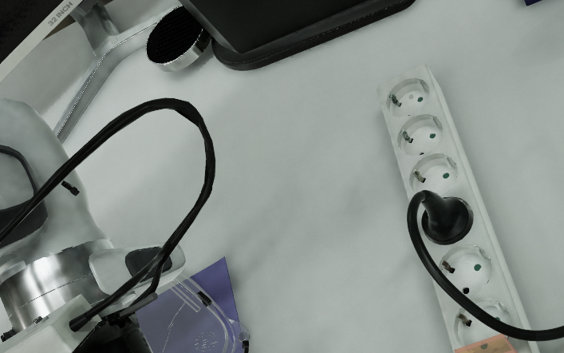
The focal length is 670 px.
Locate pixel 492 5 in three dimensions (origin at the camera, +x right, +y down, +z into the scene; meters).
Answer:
(0.194, -0.157, 0.611)

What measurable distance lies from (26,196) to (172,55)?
370 mm

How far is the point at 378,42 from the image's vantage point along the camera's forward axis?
66.6 cm

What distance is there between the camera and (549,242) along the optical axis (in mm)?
478

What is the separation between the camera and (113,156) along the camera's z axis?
2.654ft

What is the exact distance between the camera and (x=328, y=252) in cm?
57.7

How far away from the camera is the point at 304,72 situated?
70.2 centimetres

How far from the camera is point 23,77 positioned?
3.365 feet

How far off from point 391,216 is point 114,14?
59.1 cm

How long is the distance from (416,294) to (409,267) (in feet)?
0.079

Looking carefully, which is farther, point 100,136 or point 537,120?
point 537,120

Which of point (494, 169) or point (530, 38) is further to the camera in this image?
point (530, 38)

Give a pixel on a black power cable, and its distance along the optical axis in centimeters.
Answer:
(417, 237), 40.9 centimeters

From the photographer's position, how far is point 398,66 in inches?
25.06

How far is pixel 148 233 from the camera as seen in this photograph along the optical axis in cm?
71.0

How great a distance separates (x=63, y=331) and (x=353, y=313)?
0.238 m

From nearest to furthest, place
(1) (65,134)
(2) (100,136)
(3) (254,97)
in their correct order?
(2) (100,136) → (3) (254,97) → (1) (65,134)

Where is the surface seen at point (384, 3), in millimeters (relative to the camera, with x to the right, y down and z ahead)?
(103, -174, 673)
